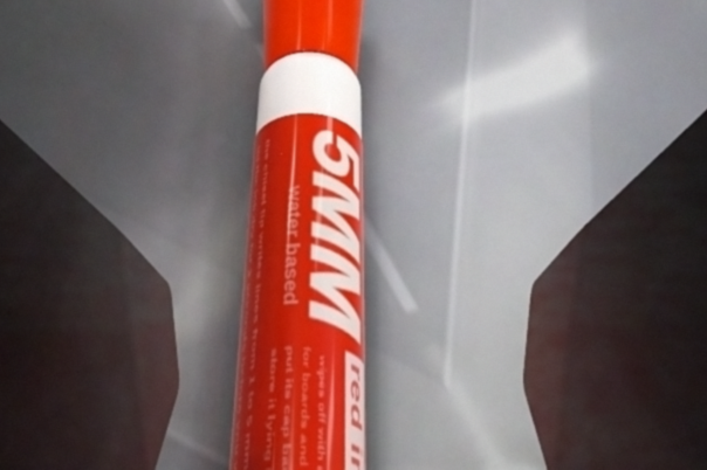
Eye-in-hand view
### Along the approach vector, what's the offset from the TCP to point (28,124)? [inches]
2.3 inches.

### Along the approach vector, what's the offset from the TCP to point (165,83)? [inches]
2.9 inches.

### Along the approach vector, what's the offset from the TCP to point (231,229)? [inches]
2.1 inches.

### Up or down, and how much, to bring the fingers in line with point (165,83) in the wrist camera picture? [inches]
Should be 0.1 inches up.

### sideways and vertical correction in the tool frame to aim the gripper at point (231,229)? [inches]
It's 0.8 inches left and 0.6 inches down.

